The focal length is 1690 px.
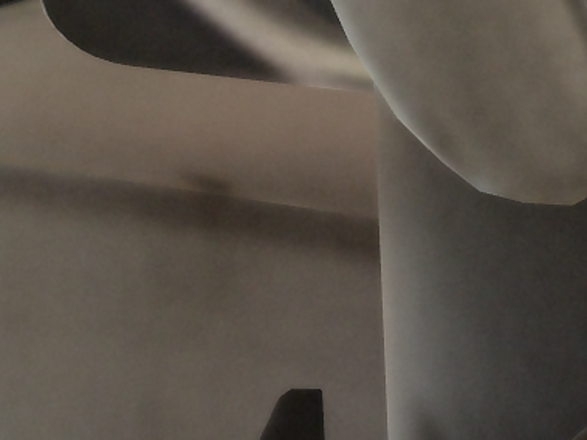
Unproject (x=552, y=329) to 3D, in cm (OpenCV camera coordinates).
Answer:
(1.5, 0.6, 9.7)

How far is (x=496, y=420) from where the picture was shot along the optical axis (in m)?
0.103

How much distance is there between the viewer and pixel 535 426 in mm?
97

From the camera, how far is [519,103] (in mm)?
61

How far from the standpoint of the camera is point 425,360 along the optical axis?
122mm

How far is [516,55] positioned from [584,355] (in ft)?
0.119

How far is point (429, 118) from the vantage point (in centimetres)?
6.2

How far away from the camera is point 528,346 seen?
0.327ft

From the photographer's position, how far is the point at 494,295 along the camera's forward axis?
4.20 inches

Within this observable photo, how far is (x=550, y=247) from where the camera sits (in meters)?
0.099

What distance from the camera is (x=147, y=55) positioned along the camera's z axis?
1.219 ft

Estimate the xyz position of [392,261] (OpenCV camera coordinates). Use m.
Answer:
(0.008, 0.003, 0.143)

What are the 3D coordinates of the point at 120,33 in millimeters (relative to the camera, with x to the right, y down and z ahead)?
(-38, -40, 366)
